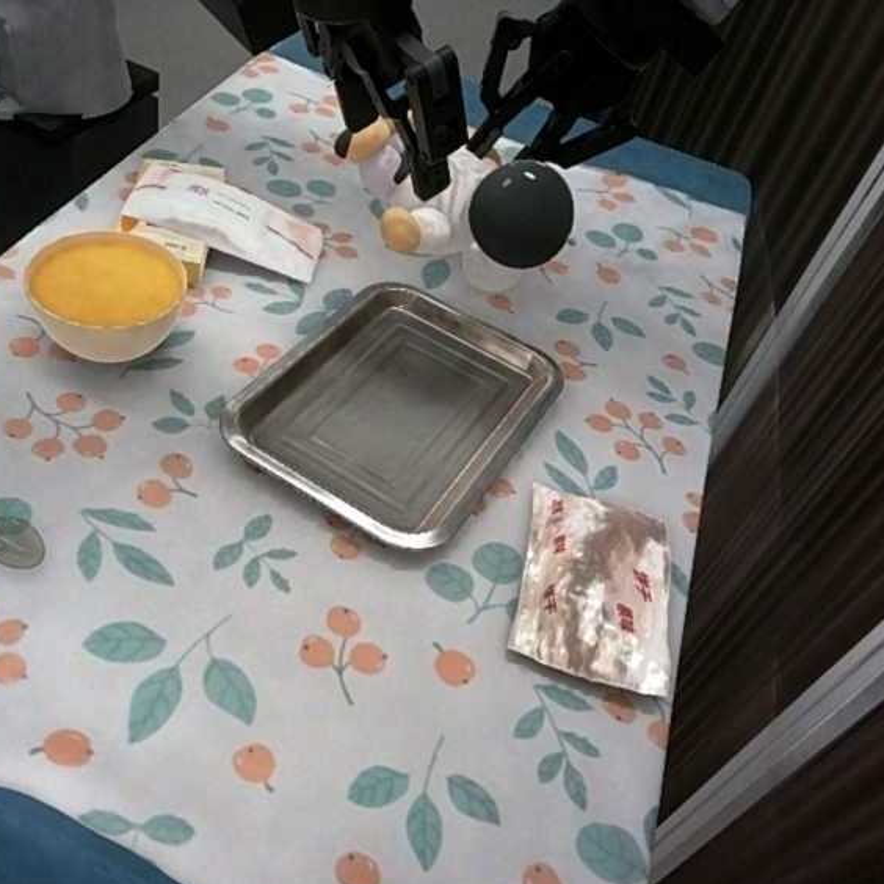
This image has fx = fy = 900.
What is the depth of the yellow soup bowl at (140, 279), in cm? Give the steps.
Physical size: about 11.3 cm
Opposite edges: (27, 296), (186, 296)
Apparent size = 186 - 27 = 159 px
Depth = focal length * physical size / apparent size = 900 * 11.3 / 159 = 64.0 cm
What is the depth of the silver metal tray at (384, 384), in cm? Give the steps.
Physical size: about 18.7 cm
Opposite edges: (295, 344), (502, 471)
Apparent size = sqrt((502 - 295)^2 + (471 - 344)^2) = 243 px
Depth = focal length * physical size / apparent size = 900 * 18.7 / 243 = 69.3 cm
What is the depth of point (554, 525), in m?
0.617
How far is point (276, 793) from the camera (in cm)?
47.9
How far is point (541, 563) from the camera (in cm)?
59.9
